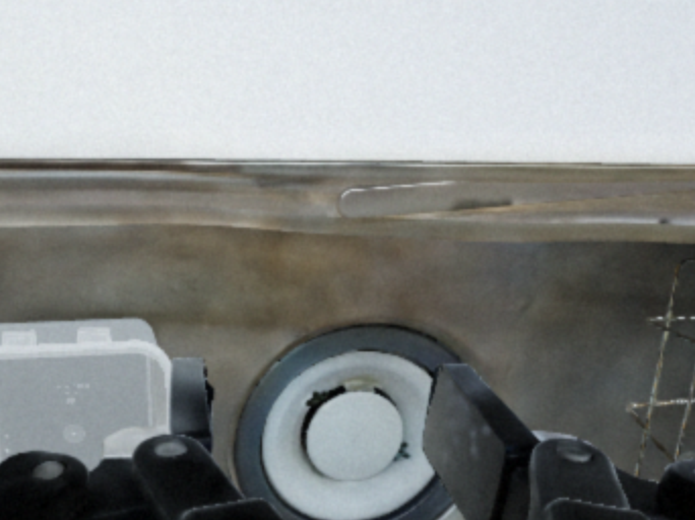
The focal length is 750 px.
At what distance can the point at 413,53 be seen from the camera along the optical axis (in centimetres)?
28.6

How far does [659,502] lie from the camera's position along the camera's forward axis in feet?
0.404

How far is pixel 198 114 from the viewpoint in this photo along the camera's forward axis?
0.268 metres

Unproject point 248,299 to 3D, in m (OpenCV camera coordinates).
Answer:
(-0.064, 0.025, 0.481)

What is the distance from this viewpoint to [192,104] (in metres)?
0.267

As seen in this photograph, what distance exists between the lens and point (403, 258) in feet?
1.639

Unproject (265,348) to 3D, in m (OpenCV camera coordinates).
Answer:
(-0.056, 0.059, 0.499)

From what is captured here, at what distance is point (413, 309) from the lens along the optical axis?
0.529m

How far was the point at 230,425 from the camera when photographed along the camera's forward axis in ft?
1.696

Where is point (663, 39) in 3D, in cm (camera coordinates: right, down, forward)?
(10.6, -7.4, 31.0)

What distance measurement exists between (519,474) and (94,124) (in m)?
0.193

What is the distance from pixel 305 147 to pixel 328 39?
1.40 inches

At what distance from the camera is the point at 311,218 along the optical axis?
0.297 metres

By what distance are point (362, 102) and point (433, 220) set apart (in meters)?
0.056

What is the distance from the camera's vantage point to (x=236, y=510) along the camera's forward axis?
0.089m
